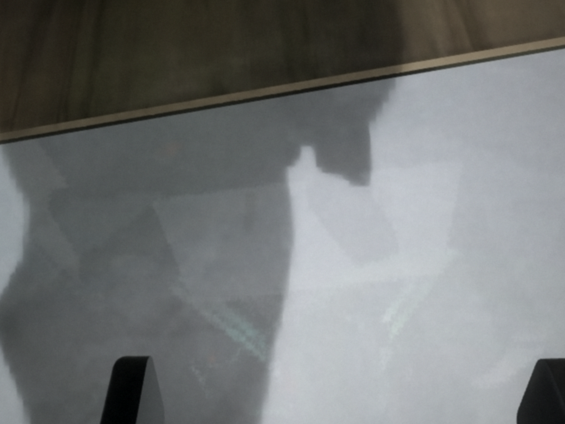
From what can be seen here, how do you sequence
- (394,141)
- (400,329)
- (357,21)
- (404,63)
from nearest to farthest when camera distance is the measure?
(400,329) → (394,141) → (404,63) → (357,21)

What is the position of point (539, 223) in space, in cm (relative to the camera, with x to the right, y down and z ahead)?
(12.5, 0.6, 31.2)

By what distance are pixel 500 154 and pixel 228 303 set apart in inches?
6.39

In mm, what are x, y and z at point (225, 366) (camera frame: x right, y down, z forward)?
(-26, 71, 293)

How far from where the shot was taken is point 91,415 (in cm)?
28.9

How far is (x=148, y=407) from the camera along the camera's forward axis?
0.377 ft

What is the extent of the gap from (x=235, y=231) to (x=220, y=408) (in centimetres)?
9.3

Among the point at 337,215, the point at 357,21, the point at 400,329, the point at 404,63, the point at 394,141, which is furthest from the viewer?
the point at 357,21

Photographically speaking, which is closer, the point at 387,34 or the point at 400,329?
the point at 400,329

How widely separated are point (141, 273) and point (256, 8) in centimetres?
21.0

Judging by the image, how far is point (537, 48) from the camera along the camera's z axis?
0.38m

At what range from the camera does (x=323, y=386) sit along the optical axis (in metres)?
0.28

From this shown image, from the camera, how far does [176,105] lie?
392mm

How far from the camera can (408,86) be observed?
375 mm

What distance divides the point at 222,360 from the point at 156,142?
0.15 metres

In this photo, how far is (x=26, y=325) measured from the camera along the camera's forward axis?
321 mm

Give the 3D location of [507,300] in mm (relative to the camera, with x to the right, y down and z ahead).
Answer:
(102, 40, 292)

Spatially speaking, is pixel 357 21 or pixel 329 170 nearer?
pixel 329 170

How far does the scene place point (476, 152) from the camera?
0.34 metres

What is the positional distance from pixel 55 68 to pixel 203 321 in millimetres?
227

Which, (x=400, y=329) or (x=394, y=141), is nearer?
(x=400, y=329)

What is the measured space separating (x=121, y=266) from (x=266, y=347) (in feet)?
0.30

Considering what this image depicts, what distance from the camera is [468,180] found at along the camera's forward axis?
332 mm
